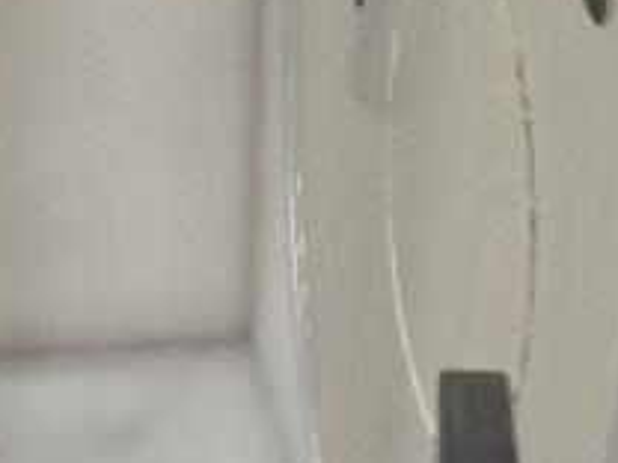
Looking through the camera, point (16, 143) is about 46.9 centimeters away.
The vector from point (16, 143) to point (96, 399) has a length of 8.3 centimeters.
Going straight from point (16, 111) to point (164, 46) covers 4.7 centimeters.
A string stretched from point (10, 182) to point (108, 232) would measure 3.4 centimeters.
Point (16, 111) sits 46.4 centimeters from the camera.
